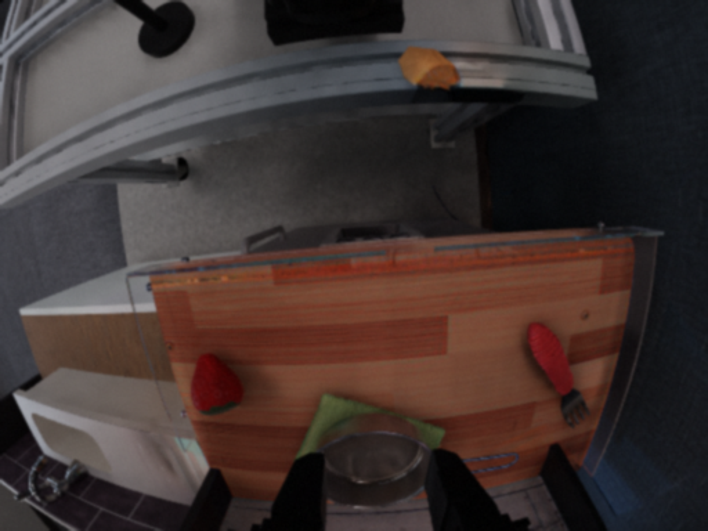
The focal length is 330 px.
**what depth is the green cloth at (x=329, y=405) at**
22.5 cm.

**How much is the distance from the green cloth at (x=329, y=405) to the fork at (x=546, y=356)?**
My estimate is 16.5 cm.

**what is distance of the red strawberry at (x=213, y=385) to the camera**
About 19.6 cm from the camera.

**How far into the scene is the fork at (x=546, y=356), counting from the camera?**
Roughly 20.3 cm from the viewpoint.

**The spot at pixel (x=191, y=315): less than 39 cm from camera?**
yes

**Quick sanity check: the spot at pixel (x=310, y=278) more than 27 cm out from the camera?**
no

